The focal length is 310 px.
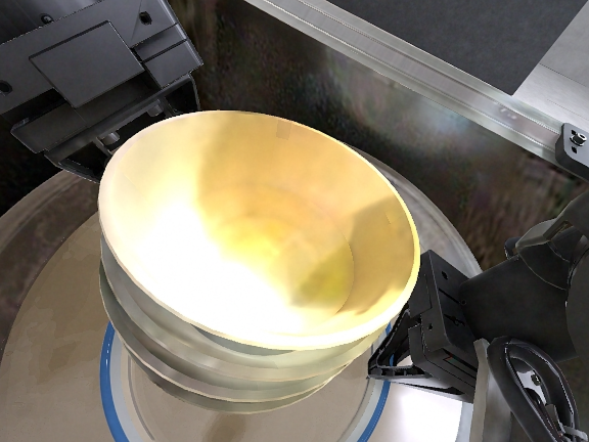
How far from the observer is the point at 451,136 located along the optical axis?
292 mm

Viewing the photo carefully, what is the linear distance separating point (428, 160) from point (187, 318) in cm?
31.2

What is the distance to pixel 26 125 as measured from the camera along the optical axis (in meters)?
0.116

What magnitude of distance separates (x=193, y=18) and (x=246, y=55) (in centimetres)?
6.4

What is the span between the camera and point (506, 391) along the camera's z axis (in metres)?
0.116

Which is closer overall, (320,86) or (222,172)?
(222,172)

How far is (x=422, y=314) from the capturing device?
0.160 m

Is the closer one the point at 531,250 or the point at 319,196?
the point at 531,250

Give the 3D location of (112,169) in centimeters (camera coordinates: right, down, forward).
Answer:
(-5.5, -1.6, 10.2)

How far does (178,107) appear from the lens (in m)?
0.155

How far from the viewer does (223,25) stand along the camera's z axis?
0.356 metres

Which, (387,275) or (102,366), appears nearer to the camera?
(387,275)

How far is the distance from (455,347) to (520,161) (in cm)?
22.2

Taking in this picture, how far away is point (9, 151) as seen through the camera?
0.278m

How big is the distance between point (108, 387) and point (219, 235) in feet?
0.418

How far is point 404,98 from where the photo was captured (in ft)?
0.966

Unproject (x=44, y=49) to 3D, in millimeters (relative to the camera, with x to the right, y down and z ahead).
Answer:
(-68, -47, 93)
